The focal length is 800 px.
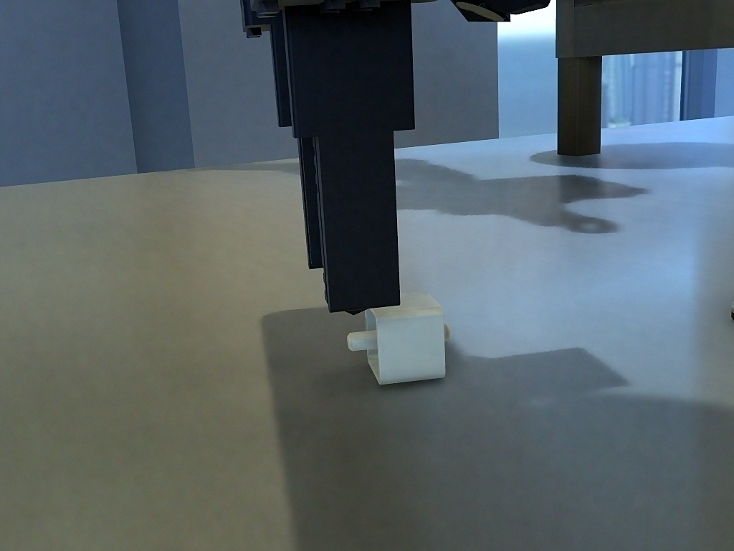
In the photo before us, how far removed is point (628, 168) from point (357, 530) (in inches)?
19.78

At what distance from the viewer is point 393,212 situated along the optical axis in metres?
0.169

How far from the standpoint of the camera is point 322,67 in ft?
0.519

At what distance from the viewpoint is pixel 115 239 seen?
0.411 meters

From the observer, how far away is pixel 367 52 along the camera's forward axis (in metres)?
0.159

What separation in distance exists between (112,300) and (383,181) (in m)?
0.158

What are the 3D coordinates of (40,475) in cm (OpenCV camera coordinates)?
(-6.5, 4.0, 16.0)

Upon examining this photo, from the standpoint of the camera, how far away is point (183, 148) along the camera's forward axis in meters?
1.719

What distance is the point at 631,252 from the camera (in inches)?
12.62

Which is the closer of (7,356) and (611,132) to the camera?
(7,356)

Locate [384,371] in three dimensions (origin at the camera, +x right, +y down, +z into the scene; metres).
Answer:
(0.004, 0.023, 0.194)

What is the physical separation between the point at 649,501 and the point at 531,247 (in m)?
0.209

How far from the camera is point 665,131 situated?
2.863 ft

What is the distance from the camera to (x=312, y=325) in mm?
248

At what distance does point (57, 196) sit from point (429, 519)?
527 millimetres

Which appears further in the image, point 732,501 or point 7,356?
point 7,356
